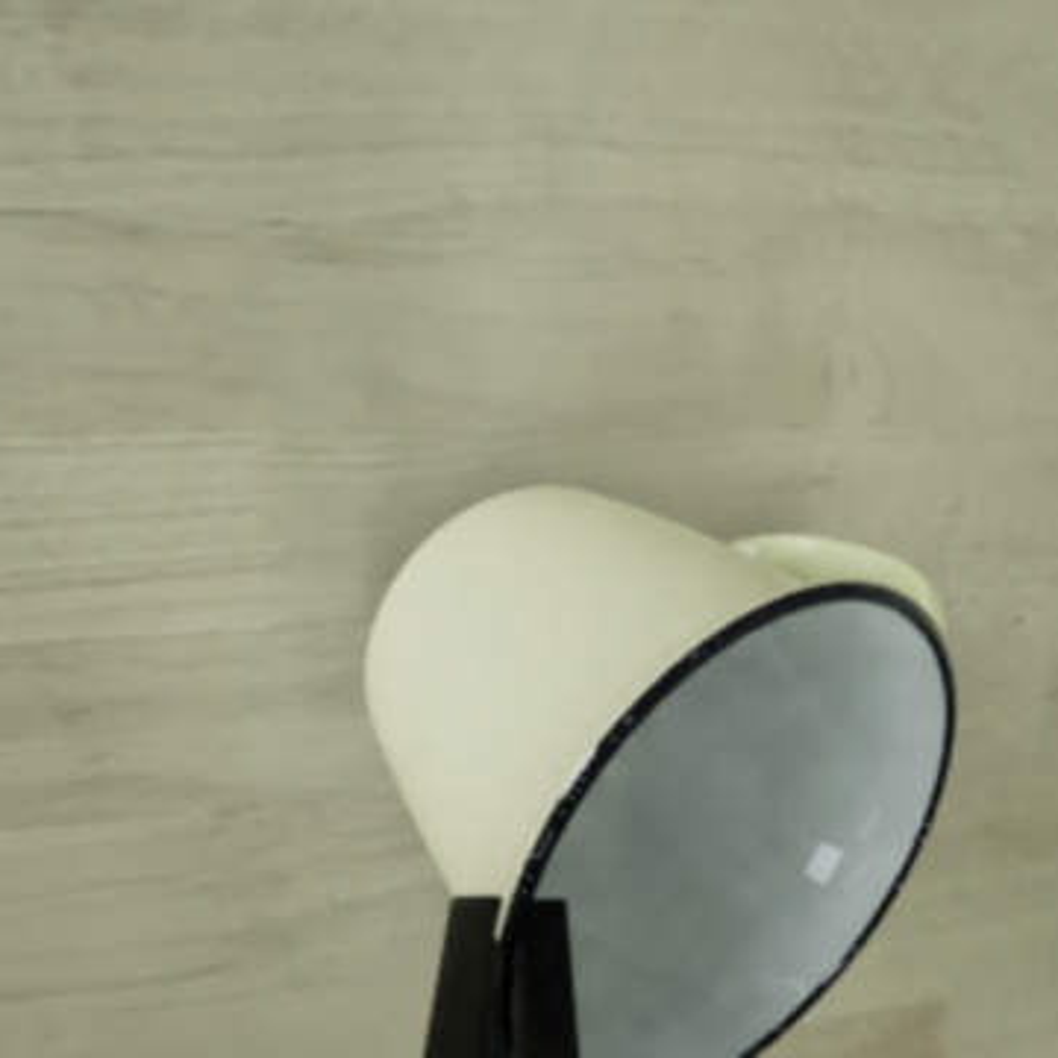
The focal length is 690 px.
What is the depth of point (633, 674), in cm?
9.4
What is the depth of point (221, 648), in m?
0.181
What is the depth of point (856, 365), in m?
0.199
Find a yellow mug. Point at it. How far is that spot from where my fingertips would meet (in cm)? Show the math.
Where the fingertips would meet: pixel (511, 955), depth ~ 9.7 cm
Yellow mug: pixel (653, 771), depth ~ 17.8 cm
Ahead = object depth - fingertip depth = 17.8 - 9.7 = 8.1 cm
Right of the fingertips ~ 3.4 cm
Down from the fingertips ~ 0.3 cm
Distance = sqrt(ahead**2 + right**2 + down**2) = sqrt(8.1**2 + 3.4**2 + 0.3**2) = 8.8 cm
